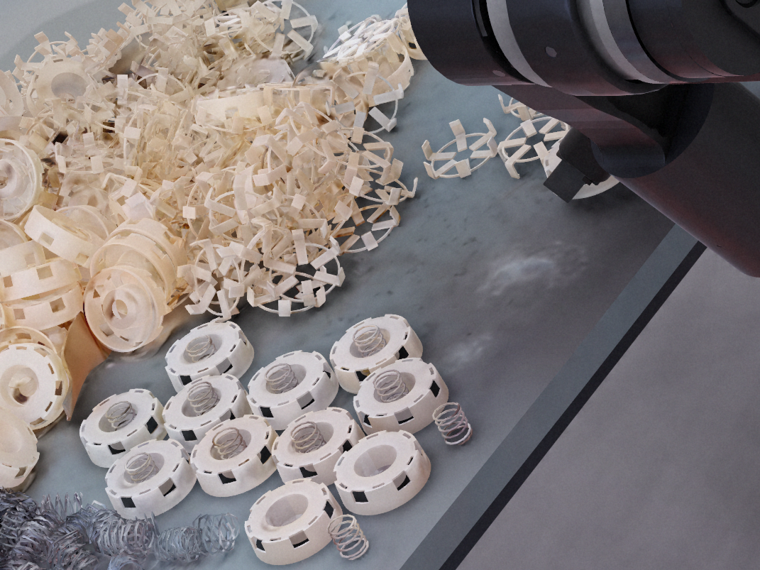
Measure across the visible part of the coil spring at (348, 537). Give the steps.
Real span ≈ 3.0 cm
Edges: (337, 517), (359, 557)
Span in the image = √((359 − 337)² + (557 − 517)²) = 46 px
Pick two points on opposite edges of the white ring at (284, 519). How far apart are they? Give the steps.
Real span ≈ 6.5 cm
Edges: (250, 543), (335, 500)
Span in the image = √((335 − 250)² + (543 − 500)²) = 95 px
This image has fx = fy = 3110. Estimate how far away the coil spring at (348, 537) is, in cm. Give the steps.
Distance from the camera = focal length × real span ÷ span in the image = 3110 × 3.0 ÷ 46 = 202.8 cm
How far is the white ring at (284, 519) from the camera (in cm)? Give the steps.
Distance from the camera = focal length × real span ÷ span in the image = 3110 × 6.5 ÷ 95 = 212.8 cm
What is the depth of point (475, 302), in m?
2.27
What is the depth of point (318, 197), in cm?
243.3
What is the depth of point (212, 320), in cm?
235.3
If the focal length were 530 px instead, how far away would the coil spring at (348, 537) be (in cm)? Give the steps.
Distance from the camera = focal length × real span ÷ span in the image = 530 × 3.0 ÷ 46 = 34.6 cm
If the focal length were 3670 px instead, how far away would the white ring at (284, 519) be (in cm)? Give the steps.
Distance from the camera = focal length × real span ÷ span in the image = 3670 × 6.5 ÷ 95 = 251.1 cm
